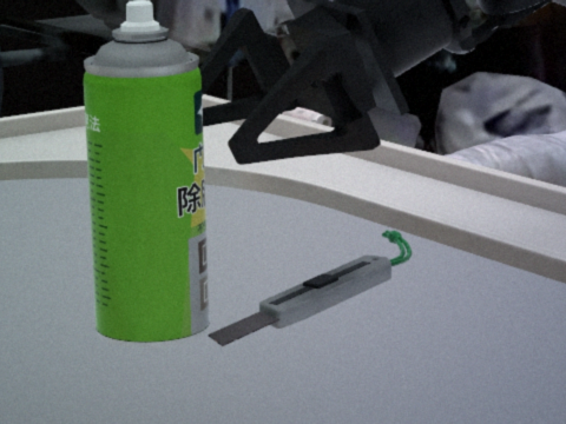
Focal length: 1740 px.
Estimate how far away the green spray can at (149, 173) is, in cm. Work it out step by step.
True size ≈ 6.4 cm
Edges: (88, 176), (203, 171)
Size in pixels = sqrt((203 - 88)^2 + (176 - 171)^2) = 115 px
Distance = focal length * true size / size in pixels = 1740 * 6.4 / 115 = 96.8 cm
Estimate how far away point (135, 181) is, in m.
0.94
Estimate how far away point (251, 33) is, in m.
1.03
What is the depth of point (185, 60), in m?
0.95
